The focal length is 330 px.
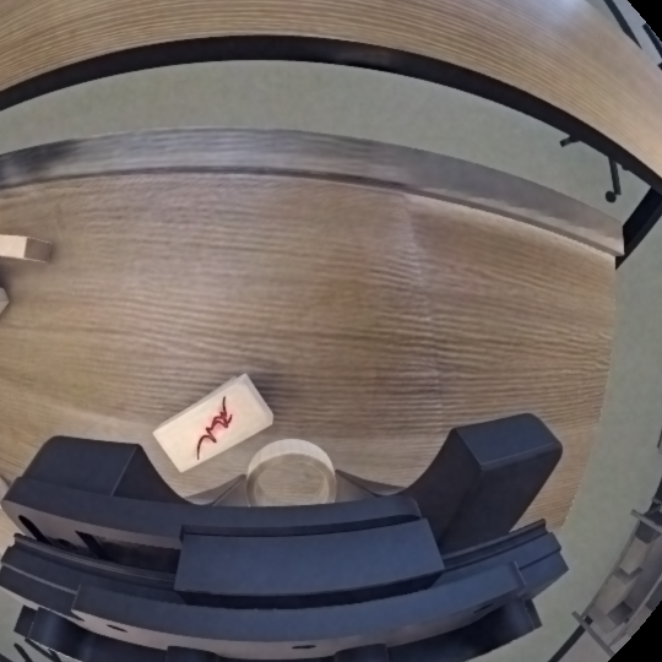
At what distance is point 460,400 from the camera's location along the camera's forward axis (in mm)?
227

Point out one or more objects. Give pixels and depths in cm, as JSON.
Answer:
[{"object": "flat wooden block", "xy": [211, 413], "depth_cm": 15.4}, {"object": "wooden ring", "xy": [326, 492], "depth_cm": 13.9}]

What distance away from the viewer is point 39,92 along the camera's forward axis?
0.06 metres

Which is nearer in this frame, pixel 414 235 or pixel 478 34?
pixel 478 34

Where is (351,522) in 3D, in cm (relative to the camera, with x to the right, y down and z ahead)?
(0.3, 2.2, 3.3)

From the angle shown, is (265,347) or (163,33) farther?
(265,347)

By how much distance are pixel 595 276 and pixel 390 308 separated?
0.745ft

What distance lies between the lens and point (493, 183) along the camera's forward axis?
0.21 m

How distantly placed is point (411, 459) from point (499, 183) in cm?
21.5

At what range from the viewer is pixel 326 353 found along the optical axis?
0.21 meters

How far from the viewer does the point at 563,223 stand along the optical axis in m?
0.22

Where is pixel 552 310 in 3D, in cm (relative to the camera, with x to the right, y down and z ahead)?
(19.1, -1.5, 23.6)

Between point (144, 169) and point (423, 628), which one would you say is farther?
point (144, 169)

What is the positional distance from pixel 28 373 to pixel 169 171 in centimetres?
19.3

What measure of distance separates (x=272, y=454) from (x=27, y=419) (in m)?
0.22

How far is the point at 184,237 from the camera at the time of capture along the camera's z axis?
18.9cm

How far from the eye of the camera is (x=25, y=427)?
0.17 meters

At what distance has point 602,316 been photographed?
0.820 feet
